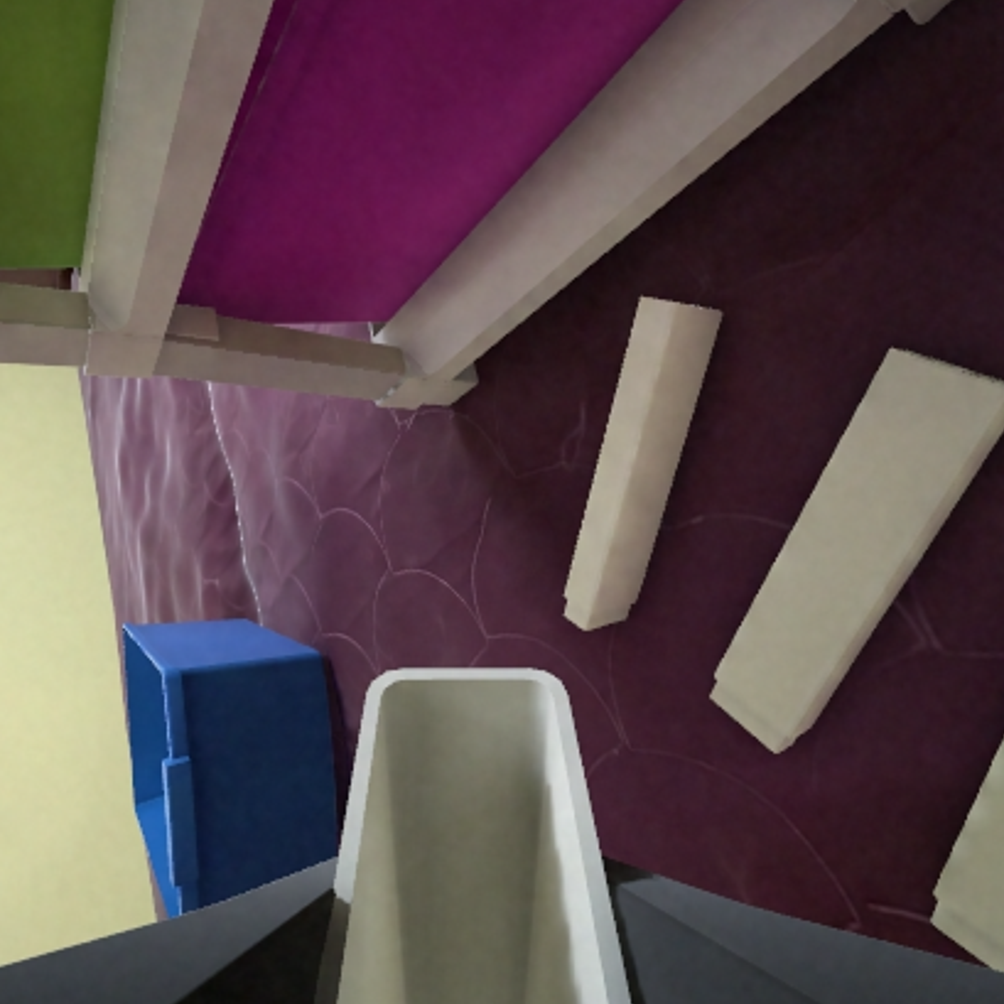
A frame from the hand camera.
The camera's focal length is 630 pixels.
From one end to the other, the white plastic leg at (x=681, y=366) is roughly 16.0 cm.
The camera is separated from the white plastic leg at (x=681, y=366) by 28.0 cm.
